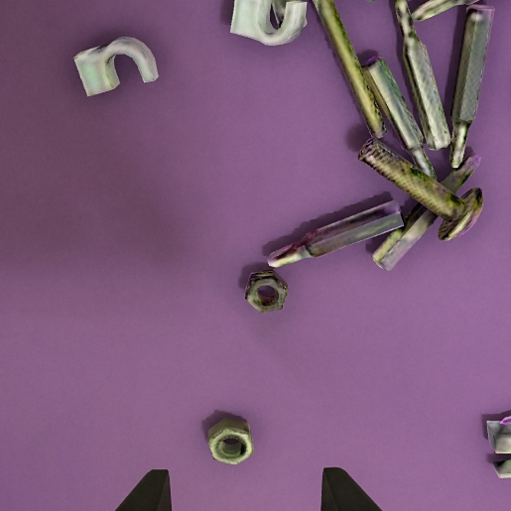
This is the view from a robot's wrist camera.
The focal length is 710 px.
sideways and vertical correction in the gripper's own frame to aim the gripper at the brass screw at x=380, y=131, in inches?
Right: 1.0 inches, up: 1.8 inches
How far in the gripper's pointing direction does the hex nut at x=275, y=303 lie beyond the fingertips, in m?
0.050 metres
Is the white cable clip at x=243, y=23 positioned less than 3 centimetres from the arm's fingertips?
No
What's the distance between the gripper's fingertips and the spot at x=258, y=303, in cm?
5.1 centimetres
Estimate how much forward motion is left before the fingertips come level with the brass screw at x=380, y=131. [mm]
51 millimetres
